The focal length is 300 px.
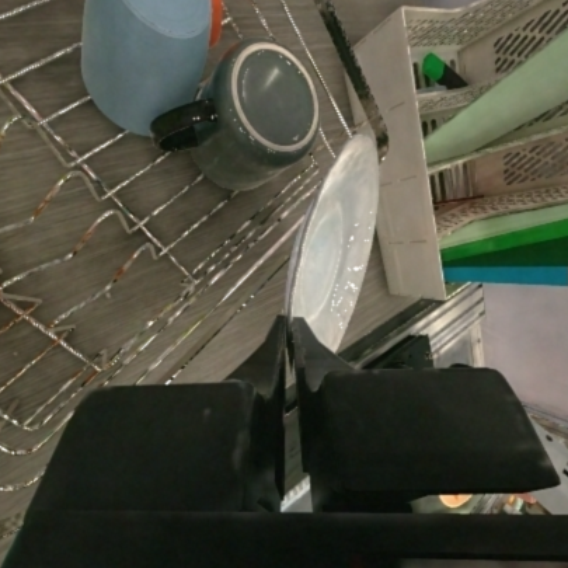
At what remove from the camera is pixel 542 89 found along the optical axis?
336 mm

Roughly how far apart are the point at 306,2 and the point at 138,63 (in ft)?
0.940

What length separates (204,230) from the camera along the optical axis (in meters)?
0.314

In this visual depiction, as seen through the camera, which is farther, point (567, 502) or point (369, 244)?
point (567, 502)

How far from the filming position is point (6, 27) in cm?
23.1

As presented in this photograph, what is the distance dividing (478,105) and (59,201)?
0.421 metres

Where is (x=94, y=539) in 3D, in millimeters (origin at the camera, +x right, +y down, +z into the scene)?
(-16, 22, 24)

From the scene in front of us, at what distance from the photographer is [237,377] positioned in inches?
2.98

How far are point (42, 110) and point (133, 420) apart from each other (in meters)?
0.315

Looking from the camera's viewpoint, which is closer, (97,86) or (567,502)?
(97,86)

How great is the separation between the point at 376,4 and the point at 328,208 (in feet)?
1.347

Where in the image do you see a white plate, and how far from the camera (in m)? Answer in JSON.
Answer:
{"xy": [319, 255], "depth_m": 0.185}

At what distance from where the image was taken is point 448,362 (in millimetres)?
563

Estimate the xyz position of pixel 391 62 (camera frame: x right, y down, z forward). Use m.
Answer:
(0.119, -0.241, 0.334)

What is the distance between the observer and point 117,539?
0.080ft

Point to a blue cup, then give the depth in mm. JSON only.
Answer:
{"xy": [132, 59], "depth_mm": 177}

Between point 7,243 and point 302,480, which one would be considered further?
point 302,480

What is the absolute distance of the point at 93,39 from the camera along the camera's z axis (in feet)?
0.597

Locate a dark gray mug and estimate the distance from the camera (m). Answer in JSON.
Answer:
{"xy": [278, 121], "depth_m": 0.220}

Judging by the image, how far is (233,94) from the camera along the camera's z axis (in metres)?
0.200

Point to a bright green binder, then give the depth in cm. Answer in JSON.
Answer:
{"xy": [488, 241], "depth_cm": 32.5}
